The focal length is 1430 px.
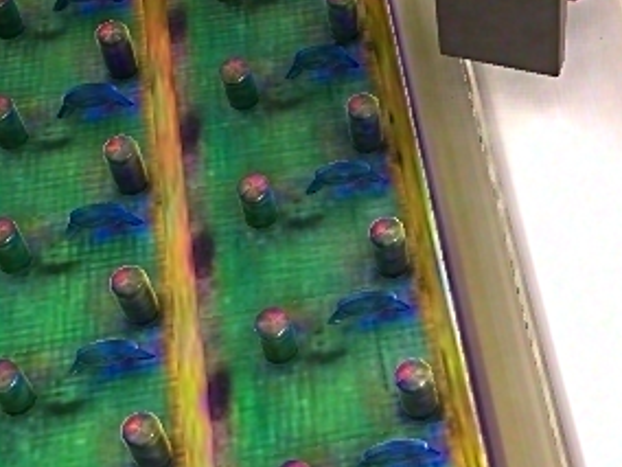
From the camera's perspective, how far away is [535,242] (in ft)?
0.849

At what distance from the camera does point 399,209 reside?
275 mm

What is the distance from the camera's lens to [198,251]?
0.275m

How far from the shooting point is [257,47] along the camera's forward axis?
0.999ft

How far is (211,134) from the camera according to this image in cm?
29.2

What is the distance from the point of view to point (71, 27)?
0.314m

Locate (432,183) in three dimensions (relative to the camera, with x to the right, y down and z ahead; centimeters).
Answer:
(2.3, -1.0, 27.2)

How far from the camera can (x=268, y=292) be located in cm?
26.7

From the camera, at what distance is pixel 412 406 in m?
0.243

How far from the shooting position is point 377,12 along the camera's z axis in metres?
0.306

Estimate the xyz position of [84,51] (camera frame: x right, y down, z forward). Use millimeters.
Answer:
(-47, -38, 310)

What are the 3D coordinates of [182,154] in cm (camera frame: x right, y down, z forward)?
(-2.5, -1.6, 29.0)

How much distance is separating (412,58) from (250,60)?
0.035 metres
